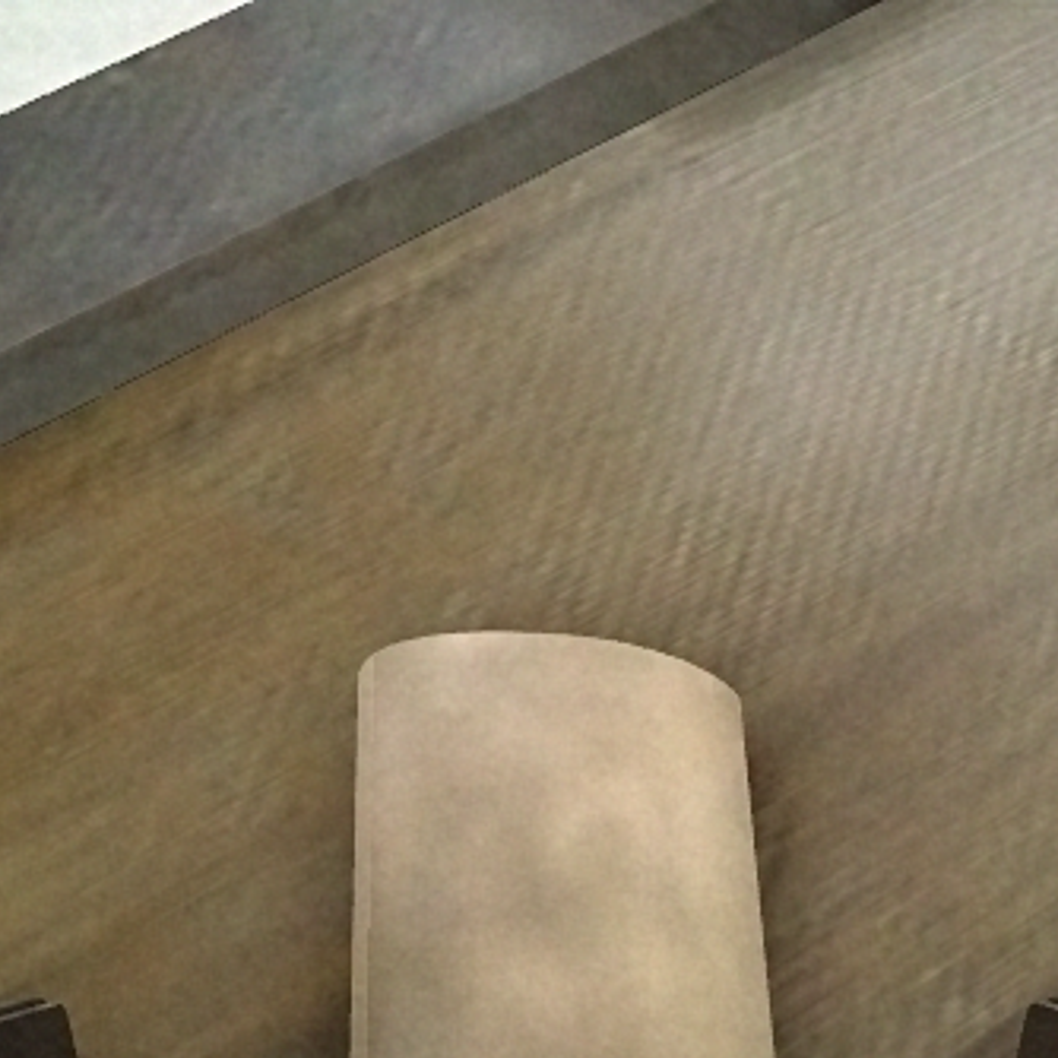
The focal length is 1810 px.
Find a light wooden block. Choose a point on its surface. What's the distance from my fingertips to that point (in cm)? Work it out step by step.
Where the fingertips would meet: pixel (547, 1049), depth ≈ 13.0 cm
Light wooden block: pixel (552, 809), depth ≈ 13.3 cm
Forward = object depth − fingertip depth = 13.3 − 13.0 = 0.3 cm
Right of the fingertips ≈ 0.0 cm
Down from the fingertips ≈ -1.7 cm
Distance = √(forward² + right² + down²) = √(0.3² + 0.0² + (-1.7)²) = 1.7 cm
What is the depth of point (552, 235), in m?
0.200
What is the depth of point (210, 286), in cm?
20.5
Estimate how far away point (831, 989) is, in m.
0.158
